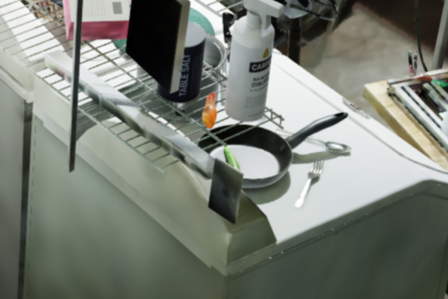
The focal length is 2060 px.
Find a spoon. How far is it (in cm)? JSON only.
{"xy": [335, 145], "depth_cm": 443.8}
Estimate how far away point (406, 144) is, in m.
4.589
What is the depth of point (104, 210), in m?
4.371
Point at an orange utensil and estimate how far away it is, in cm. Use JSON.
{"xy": [211, 112], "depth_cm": 392.7}
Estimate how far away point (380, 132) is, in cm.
456.9
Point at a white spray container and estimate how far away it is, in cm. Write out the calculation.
Location: (246, 64)
Edge pixels: (230, 54), (270, 62)
Span in the image = √((270 - 230)² + (62 - 54)²) = 41 px
Actual span ≈ 7.8 cm
Distance = focal length · actual span / span in the image = 2060 · 7.8 / 41 = 391.9 cm
